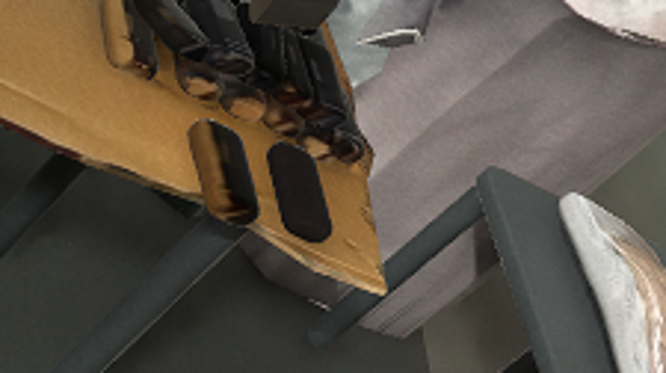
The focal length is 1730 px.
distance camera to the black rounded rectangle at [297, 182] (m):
1.19
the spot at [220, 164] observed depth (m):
1.14
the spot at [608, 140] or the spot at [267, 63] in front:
spot at [267, 63]
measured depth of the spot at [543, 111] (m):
1.63
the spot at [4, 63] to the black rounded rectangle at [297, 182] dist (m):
0.23
